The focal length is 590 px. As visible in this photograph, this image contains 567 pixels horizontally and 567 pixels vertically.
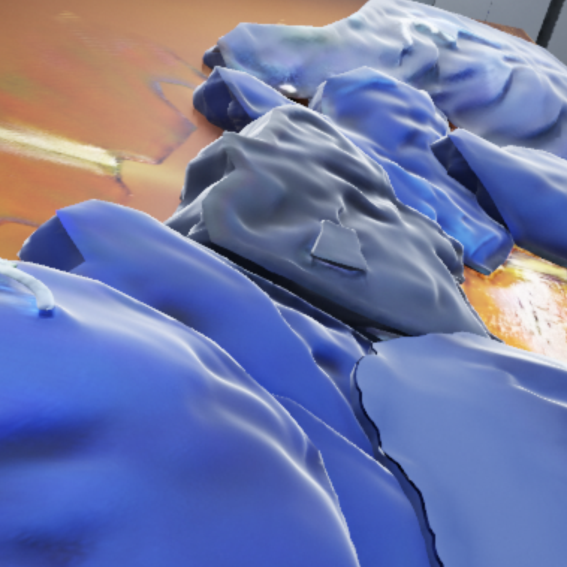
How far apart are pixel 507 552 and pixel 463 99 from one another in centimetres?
128.1

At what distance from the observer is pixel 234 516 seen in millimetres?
262

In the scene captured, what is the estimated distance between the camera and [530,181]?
915 mm

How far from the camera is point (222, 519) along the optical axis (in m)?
0.259

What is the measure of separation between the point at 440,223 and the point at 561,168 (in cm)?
32.1

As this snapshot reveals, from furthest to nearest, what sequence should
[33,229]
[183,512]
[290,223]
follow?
[33,229] > [290,223] > [183,512]

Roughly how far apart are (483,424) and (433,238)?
38.5cm

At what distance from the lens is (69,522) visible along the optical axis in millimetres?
243

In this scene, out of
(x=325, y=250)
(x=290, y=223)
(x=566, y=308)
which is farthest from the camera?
(x=566, y=308)

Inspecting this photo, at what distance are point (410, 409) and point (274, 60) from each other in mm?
1081

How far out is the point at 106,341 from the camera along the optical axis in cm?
31.4

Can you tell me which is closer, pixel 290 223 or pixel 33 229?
pixel 290 223

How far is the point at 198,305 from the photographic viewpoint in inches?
19.18

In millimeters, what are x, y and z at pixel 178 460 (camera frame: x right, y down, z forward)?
(-49, 83, 273)

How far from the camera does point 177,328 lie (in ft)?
1.364

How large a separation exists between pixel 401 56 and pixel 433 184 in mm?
624

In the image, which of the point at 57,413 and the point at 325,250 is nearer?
the point at 57,413

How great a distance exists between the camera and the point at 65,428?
274 millimetres

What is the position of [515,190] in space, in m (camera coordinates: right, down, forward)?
(0.358, -0.142, 0.915)

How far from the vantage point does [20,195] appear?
81.8 centimetres

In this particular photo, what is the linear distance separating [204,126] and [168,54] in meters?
0.576

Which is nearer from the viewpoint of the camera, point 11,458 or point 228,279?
point 11,458

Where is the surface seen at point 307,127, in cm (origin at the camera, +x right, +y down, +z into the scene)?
(3.5, -22.9, 88.2)
